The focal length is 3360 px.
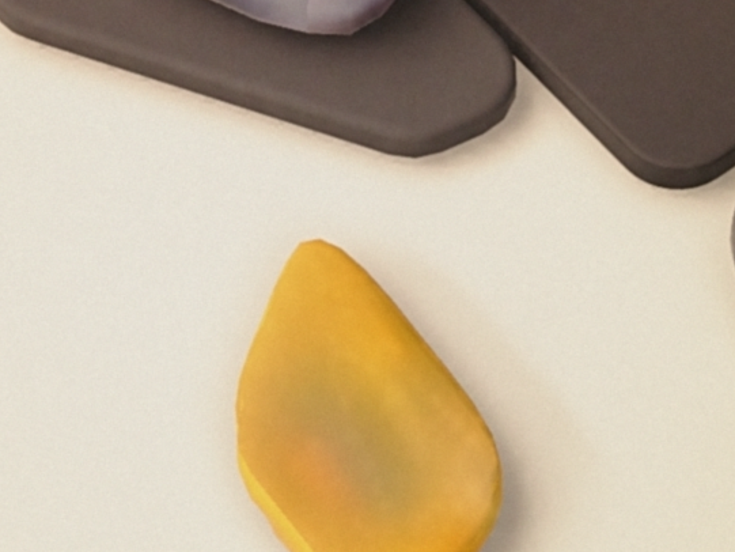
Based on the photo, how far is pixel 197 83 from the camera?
24.42 inches

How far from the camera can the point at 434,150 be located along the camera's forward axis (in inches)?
24.21

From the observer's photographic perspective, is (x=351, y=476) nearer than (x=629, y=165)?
Yes

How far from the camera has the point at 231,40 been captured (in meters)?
0.622

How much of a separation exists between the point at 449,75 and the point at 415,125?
1.3 cm

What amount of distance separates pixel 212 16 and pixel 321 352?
78 mm

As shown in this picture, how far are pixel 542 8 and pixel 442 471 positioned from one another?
0.338 ft

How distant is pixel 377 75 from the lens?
618 millimetres

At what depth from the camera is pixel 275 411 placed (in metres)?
0.575

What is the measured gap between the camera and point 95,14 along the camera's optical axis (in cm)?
62.5

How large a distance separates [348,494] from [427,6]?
107 millimetres

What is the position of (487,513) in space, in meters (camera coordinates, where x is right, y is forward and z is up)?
(0.020, 0.566, -0.040)

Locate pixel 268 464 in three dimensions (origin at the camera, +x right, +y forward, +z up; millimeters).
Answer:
(-17, 570, -32)

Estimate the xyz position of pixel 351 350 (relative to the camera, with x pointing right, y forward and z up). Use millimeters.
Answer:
(-3, 581, -13)

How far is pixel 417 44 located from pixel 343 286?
5.7 cm

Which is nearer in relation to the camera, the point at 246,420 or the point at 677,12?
the point at 246,420

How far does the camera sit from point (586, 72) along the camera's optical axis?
2.028 ft

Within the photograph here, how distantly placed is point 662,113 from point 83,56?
0.356 ft

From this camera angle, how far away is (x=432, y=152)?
61.6cm

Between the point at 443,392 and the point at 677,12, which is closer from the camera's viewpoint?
the point at 443,392

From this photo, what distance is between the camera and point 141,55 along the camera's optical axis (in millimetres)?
621
